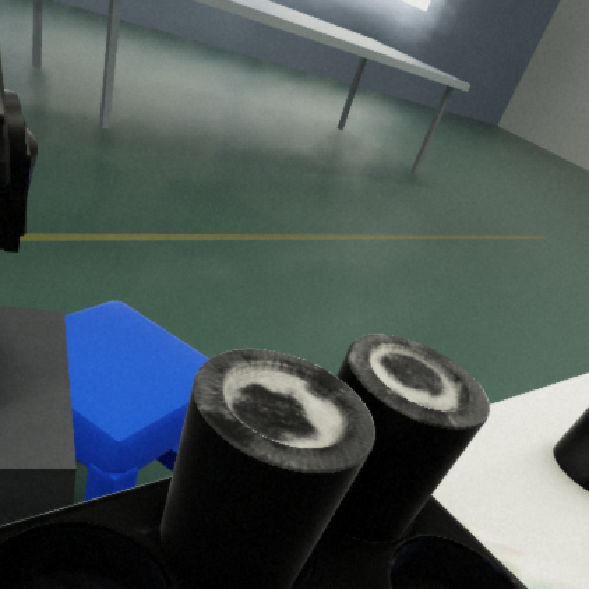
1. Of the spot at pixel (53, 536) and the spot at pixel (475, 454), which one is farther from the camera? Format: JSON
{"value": "spot at pixel (475, 454)"}
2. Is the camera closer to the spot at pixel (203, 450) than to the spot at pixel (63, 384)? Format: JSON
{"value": true}
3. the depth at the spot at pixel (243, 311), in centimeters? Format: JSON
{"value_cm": 202.9}
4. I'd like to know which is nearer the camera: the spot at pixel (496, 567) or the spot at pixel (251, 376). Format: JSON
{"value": "spot at pixel (251, 376)"}
